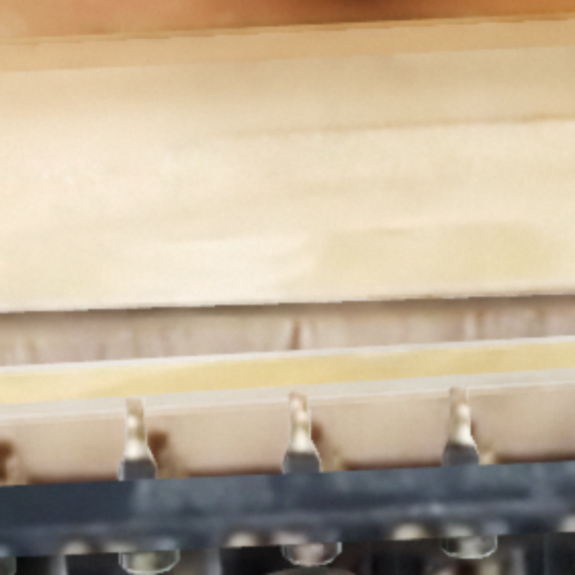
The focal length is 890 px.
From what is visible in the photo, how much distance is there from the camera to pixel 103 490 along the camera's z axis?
0.344 feet

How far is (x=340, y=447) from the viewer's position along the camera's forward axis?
0.122 metres

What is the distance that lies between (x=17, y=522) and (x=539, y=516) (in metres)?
0.062

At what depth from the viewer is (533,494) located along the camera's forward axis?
0.343 feet

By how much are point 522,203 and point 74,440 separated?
0.100 metres

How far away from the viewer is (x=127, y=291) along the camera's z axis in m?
0.175

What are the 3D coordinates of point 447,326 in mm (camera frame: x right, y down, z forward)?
(34, 8, 189)

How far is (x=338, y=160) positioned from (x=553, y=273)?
0.157 ft

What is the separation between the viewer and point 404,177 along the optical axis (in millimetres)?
176

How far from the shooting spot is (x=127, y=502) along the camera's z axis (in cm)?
10.5

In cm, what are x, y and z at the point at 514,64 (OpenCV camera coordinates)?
(4.4, -4.3, 17.6)

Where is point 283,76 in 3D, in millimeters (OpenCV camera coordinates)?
(-1, -40, 176)

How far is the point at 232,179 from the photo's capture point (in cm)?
17.5

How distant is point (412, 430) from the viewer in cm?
12.2

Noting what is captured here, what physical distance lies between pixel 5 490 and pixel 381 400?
50 mm

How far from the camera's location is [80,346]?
0.619 feet
